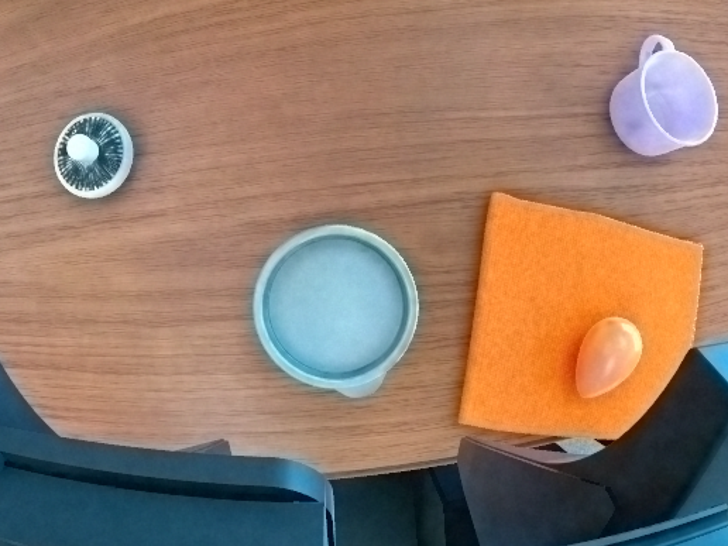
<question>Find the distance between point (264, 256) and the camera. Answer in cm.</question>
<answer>25.3 cm.</answer>
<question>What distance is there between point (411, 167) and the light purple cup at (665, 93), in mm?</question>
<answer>164 mm.</answer>
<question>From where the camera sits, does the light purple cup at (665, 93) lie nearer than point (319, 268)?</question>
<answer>Nope.</answer>
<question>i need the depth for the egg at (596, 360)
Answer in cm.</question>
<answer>22.9 cm.</answer>
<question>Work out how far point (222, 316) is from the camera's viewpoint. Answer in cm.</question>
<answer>25.3 cm.</answer>
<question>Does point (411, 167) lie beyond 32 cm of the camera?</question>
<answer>Nope.</answer>
